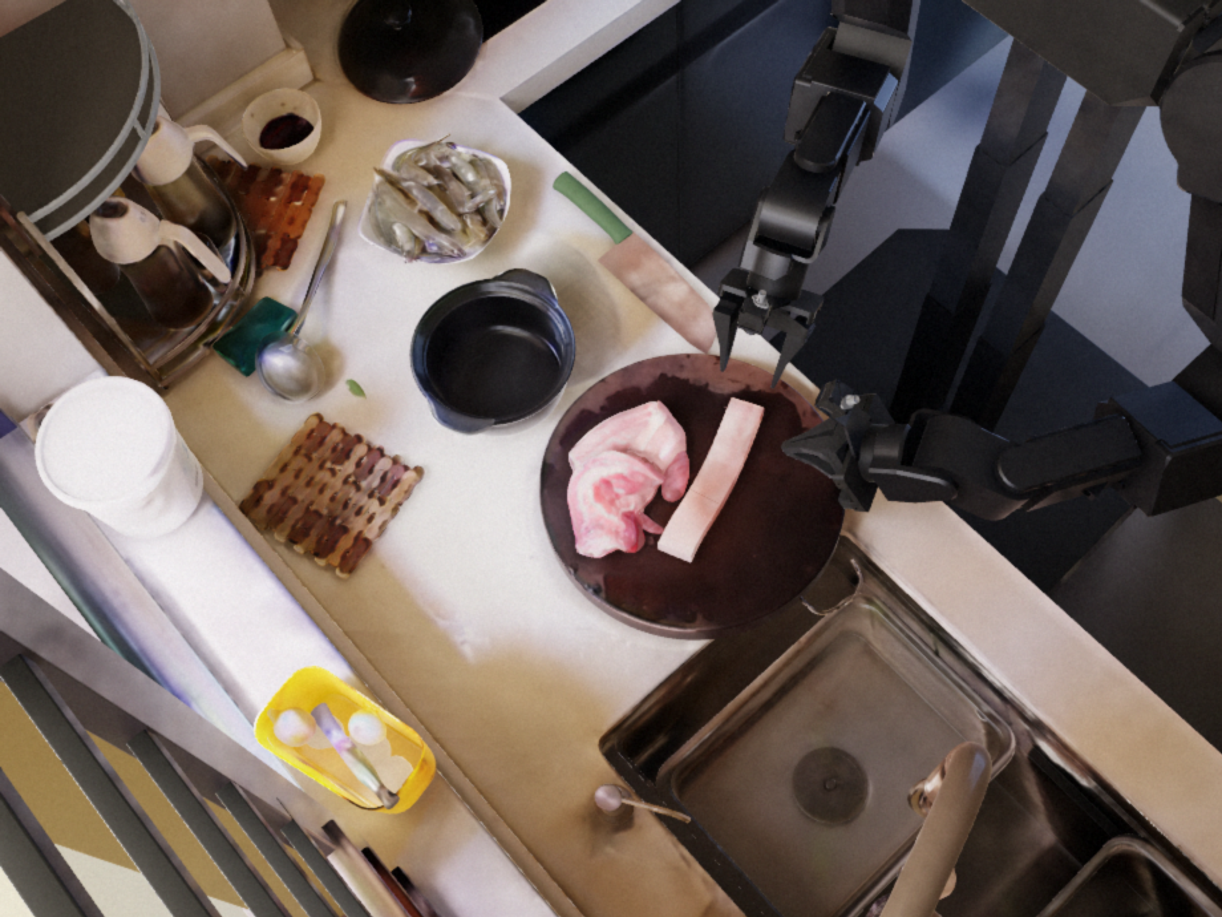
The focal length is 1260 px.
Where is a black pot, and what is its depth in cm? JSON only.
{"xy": [493, 372], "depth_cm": 146.5}
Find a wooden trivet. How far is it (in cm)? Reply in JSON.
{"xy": [319, 472], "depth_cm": 141.7}
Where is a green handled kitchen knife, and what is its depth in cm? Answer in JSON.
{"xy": [663, 283], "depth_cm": 151.5}
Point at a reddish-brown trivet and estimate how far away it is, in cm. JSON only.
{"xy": [286, 214], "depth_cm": 155.6}
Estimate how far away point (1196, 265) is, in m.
1.115
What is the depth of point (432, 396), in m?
1.370
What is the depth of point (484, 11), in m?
1.685
